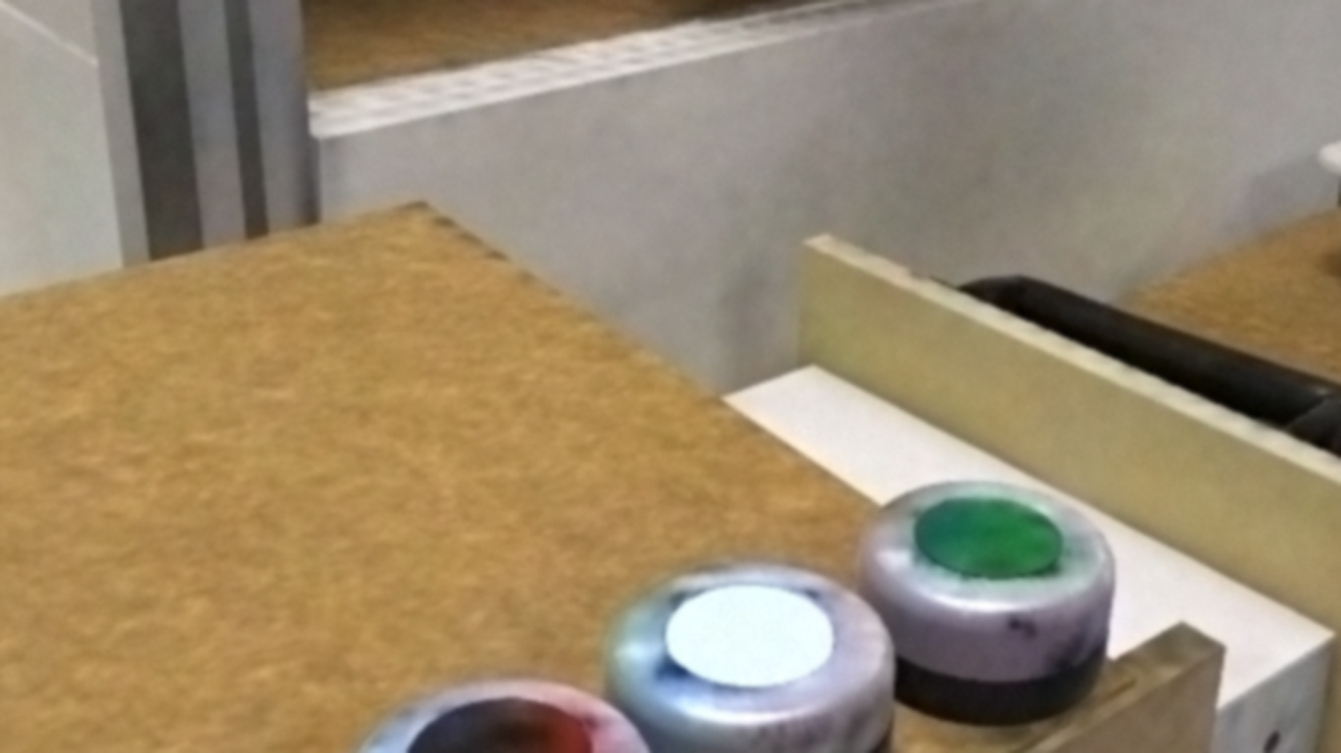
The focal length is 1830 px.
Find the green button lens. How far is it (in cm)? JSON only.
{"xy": [1009, 544], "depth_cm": 48.8}
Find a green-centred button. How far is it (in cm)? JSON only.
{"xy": [1060, 631], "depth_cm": 47.1}
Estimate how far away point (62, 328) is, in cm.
65.7
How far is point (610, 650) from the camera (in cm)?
44.3
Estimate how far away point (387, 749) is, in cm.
40.1
